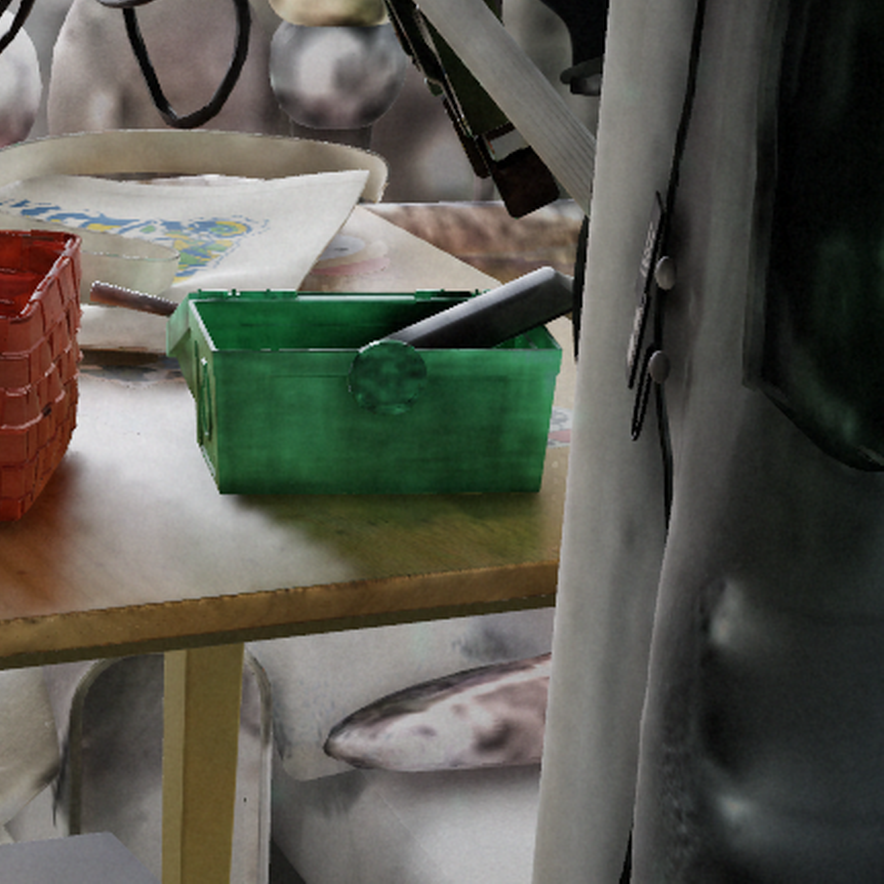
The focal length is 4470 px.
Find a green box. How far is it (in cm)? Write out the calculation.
Position in the image: (456, 413)
Edges: (190, 391), (553, 391)
Size in pixels = 553 - 190 = 363 px
True size ~ 14.5 cm
Distance = focal length * true size / size in pixels = 4470 * 14.5 / 363 = 178.6 cm
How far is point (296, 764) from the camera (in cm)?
292.2
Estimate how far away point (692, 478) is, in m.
1.29
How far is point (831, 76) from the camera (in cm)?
122.9
